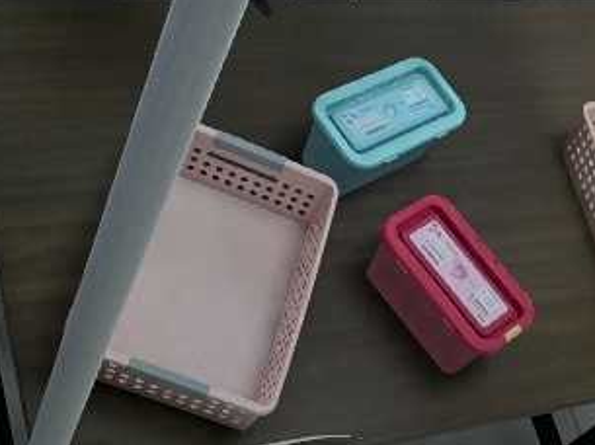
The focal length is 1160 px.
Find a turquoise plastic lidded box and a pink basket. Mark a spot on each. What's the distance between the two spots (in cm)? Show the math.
Turquoise plastic lidded box: at (381, 135), depth ≈ 132.3 cm
Pink basket: at (209, 307), depth ≈ 124.1 cm
Gap in the image plane ≈ 26.2 cm
Depth gap = 132.3 - 124.1 = 8.2 cm
Straight-line distance = √(gap in the image plane² + depth gap²) = √(26.2² + 8.2²) = 27.5 cm
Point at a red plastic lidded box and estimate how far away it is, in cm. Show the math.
Pixel: (445, 250)
Opposite edges: (391, 216), (497, 349)
Apparent size = √((497 - 391)² + (349 - 216)²) = 170 px
Physical size ≈ 18.3 cm
Depth = focal length · physical size / apparent size = 1160 · 18.3 / 170 = 124.9 cm
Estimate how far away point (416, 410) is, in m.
1.280
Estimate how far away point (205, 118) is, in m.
1.360
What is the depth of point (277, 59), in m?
1.445
